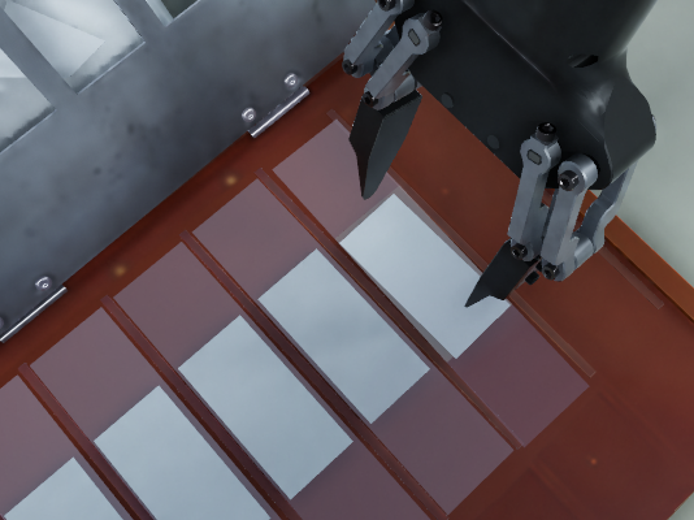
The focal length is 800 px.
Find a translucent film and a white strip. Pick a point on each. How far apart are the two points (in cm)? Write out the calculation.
Translucent film: pixel (345, 498), depth ≈ 33.8 cm
White strip: pixel (387, 238), depth ≈ 36.7 cm
Gap in the image plane ≈ 11.3 cm
Depth gap = 36.7 − 33.8 = 2.9 cm
Straight-line distance = √(gap in the image plane² + depth gap²) = √(11.3² + 2.9²) = 11.7 cm
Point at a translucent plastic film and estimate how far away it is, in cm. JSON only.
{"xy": [525, 358], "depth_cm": 35.4}
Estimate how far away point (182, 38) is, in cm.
33.9
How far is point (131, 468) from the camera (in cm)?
33.9
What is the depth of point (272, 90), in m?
0.374
